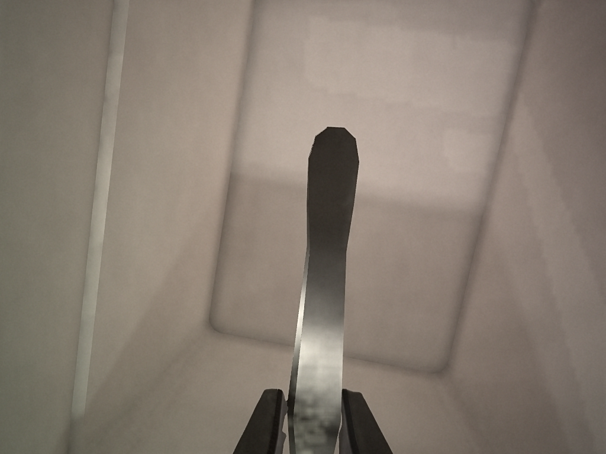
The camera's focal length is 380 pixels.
Prompt: does the metal tweezers at <322, 344> exceed 16cm in distance from the camera
Options: No | Yes
Response: No

Prompt: Work out how far the metal tweezers at <322, 344> is from the point at <520, 344>.
Options: 4.2cm | 16.5cm | 8.3cm
Response: 16.5cm

Prompt: In terms of distance from the camera, does the point at <401, 278> exceed the point at <511, 236>?
Options: No | Yes
Response: Yes

Prompt: distance from camera to the point at <385, 78>?
Options: 35.8cm | 24.9cm
Response: 24.9cm

Prompt: Is the point at <528, 58> nearer the camera than the point at <520, 344> is?
Options: Yes | No
Response: No

Prompt: Can you estimate how far the point at <187, 237> is from the point at <160, 308>?
Options: 4.1cm | 6.8cm | 11.2cm | 18.6cm
Response: 4.1cm

